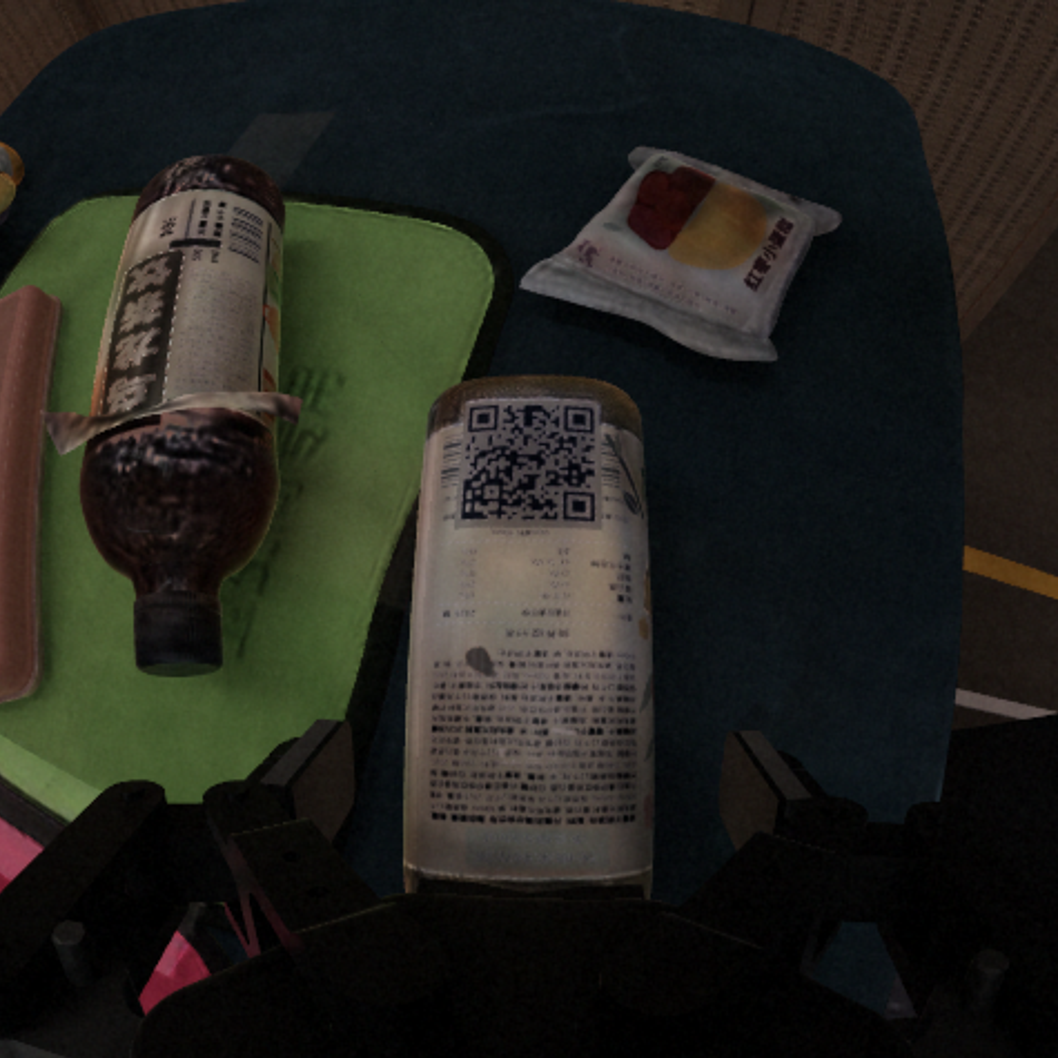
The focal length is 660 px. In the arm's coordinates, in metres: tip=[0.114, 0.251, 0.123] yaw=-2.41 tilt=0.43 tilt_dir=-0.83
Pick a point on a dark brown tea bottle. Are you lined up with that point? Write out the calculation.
Dark brown tea bottle: at (170, 433)
Going straight down, the gripper lands at: (539, 758)
Offset right in the picture: about -0.102 m
Offset up in the picture: about 0.078 m
Picture right, in the arm's axes = (cos(yaw), sin(yaw)) = (cos(-2.41), sin(-2.41)) = (-0.744, -0.668)
Picture up, in the arm's axes = (-sin(yaw), cos(yaw)) = (0.668, -0.744)
Move = offset right * picture right + offset up * picture up = -0.102 * (-0.744, -0.668) + 0.078 * (0.668, -0.744) = (0.128, 0.010) m
Target = tip + move = (0.114, 0.251) + (0.128, 0.010) = (0.242, 0.261) m
Length of the move = sqrt(0.128^2 + 0.010^2) = 0.128 m
Lined up (within 0.02 m)? 0.128 >= 0.02, so no
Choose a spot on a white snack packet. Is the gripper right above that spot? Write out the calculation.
White snack packet: at (716, 279)
Going straight down, the gripper lands at: (539, 758)
Offset right in the picture: about 0.060 m
Offset up in the picture: about 0.163 m
Picture right, in the arm's axes = (cos(yaw), sin(yaw)) = (cos(-2.41), sin(-2.41)) = (-0.744, -0.668)
Picture up, in the arm's axes = (-sin(yaw), cos(yaw)) = (0.668, -0.744)
Move = offset right * picture right + offset up * picture up = 0.060 * (-0.744, -0.668) + 0.163 * (0.668, -0.744) = (0.064, -0.161) m
Target = tip + move = (0.114, 0.251) + (0.064, -0.161) = (0.178, 0.090) m
Length of the move = sqrt(0.064^2 + (-0.161)^2) = 0.173 m
Lined up (within 0.02 m)? 0.173 >= 0.02, so no
